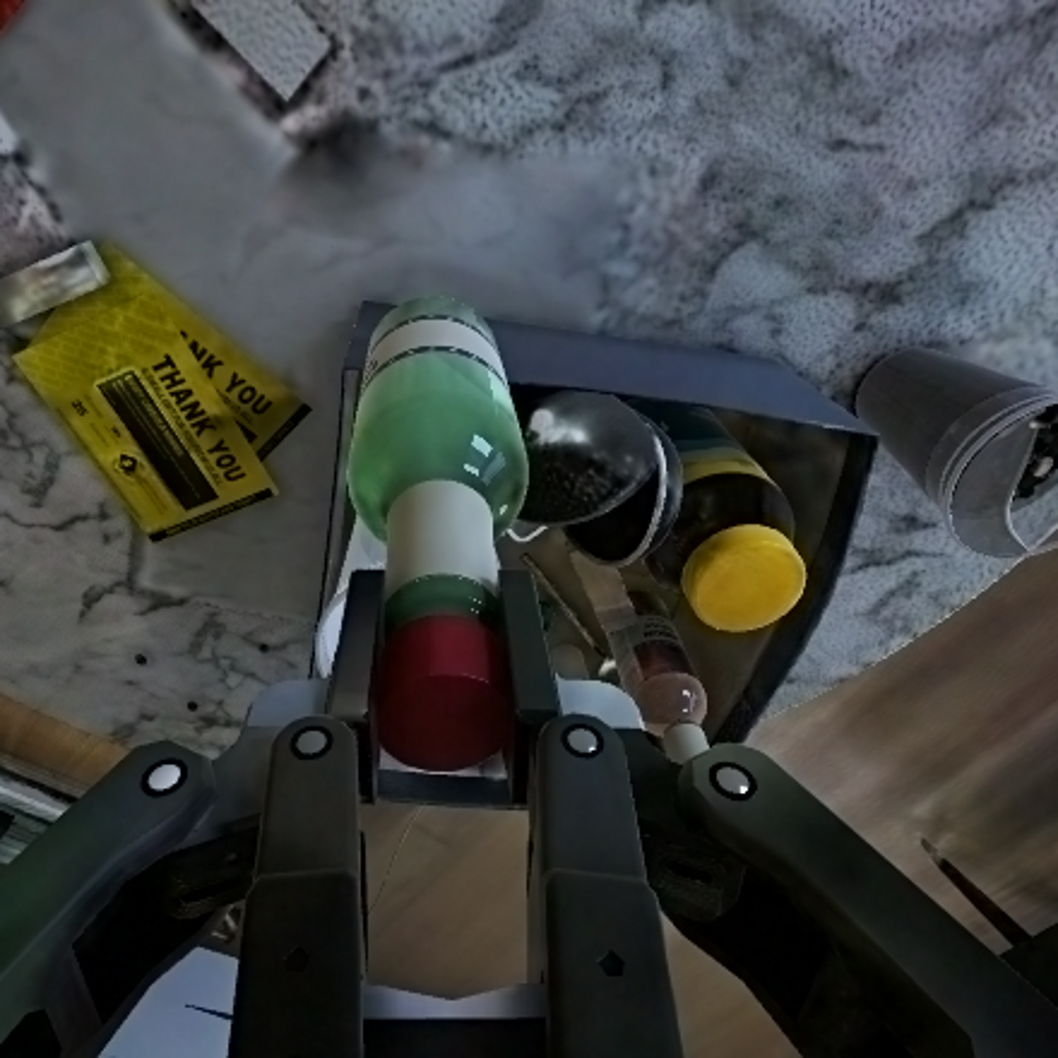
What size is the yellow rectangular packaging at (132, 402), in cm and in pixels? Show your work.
True size ≈ 15.2 cm
Edge pixels: (82, 322), (206, 521)
Size in the image = √((206 − 82)² + (521 − 322)²) = 234 px
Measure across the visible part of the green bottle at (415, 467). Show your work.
True size ≈ 4.6 cm
Edge pixels: (346, 471), (528, 463)
Size in the image = √((528 − 346)² + (471 − 463)²) = 182 px
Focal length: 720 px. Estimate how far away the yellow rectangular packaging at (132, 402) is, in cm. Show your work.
Depth = focal length × true size / size in the image = 720 × 15.2 / 234 = 46.8 cm
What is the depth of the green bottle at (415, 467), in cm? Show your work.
Depth = focal length × true size / size in the image = 720 × 4.6 / 182 = 18.2 cm
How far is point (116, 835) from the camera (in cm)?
8.5
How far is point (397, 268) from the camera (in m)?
0.426
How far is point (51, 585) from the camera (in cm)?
53.6
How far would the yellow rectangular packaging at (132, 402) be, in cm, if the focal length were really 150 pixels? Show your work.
Depth = focal length × true size / size in the image = 150 × 15.2 / 234 = 9.7 cm
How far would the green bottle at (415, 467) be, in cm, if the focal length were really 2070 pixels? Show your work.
Depth = focal length × true size / size in the image = 2070 × 4.6 / 182 = 52.3 cm
